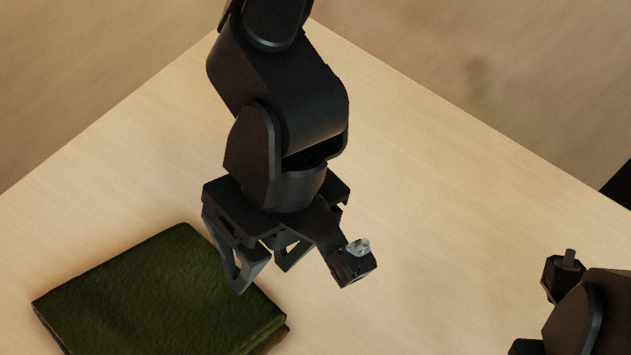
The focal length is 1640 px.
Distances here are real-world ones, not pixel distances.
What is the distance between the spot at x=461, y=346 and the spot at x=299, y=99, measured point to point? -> approximately 28 centimeters
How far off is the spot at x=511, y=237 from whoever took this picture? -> approximately 141 centimeters
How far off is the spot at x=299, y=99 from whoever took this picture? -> approximately 118 centimeters
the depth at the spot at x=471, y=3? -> approximately 266 centimeters
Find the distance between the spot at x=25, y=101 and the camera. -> approximately 251 centimeters
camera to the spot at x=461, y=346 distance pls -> approximately 133 centimeters
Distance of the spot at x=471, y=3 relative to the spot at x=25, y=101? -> approximately 73 centimeters
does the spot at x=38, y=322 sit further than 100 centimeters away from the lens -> yep
